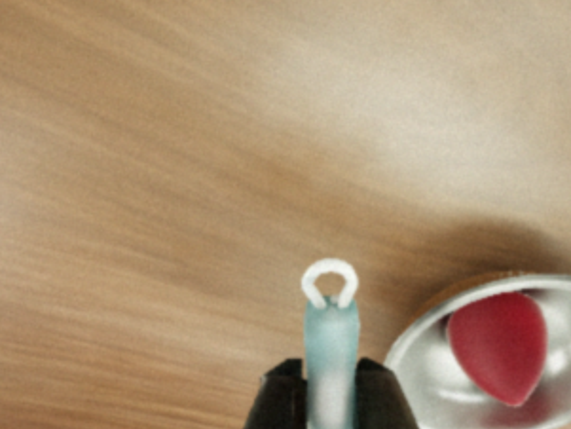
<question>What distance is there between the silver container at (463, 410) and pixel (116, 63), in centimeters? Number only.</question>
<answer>20</answer>
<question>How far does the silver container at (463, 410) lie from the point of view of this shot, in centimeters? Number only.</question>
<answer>16</answer>
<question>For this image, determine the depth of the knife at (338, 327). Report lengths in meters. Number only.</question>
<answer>0.08</answer>
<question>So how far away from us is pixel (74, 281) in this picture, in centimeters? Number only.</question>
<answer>16</answer>
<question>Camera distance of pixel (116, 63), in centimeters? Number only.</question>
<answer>12</answer>
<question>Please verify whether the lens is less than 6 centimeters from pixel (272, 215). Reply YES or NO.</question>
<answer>NO</answer>
